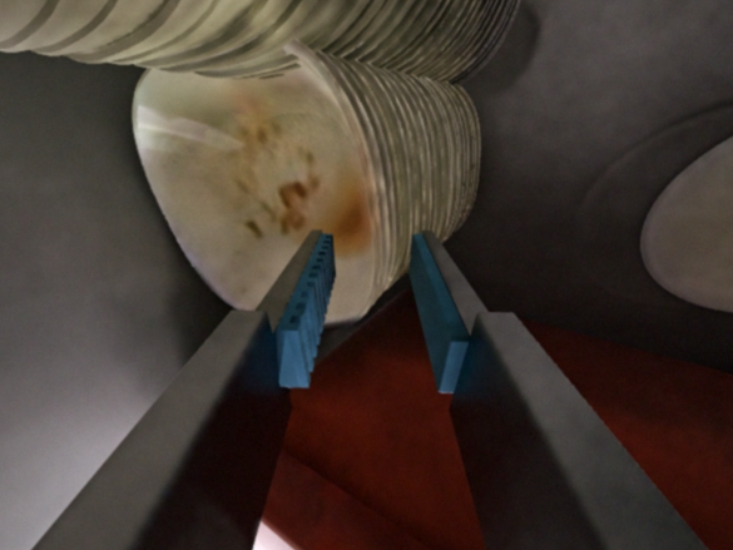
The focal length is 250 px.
Q1. Does the gap between the lens and the point at <615, 490> exceed 0.9 centimetres?
A1. yes

Q2. depth of the point at <290, 241>
Round it. Tell me briefly.
A2. Approximately 18 centimetres.

Q3. What's the camera depth reading for the point at <120, 506>? Round it. Tell me briefly.
A3. The point at <120, 506> sits about 2 centimetres away.

Q4. Would the point at <684, 179> be farther from the viewpoint than the point at <405, 490>?
A4. yes

